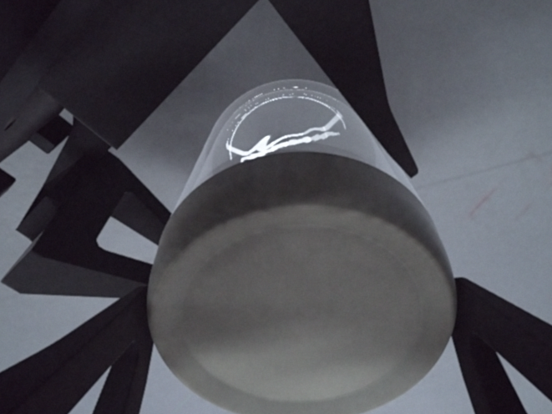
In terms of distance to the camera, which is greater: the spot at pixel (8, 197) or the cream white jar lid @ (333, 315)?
spot at pixel (8, 197)

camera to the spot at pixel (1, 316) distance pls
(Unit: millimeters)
256

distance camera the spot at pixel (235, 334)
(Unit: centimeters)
10.9

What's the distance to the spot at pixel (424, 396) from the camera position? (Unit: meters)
0.288

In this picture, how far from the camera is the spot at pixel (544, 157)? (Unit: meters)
0.197

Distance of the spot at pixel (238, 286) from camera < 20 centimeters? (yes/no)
Yes.

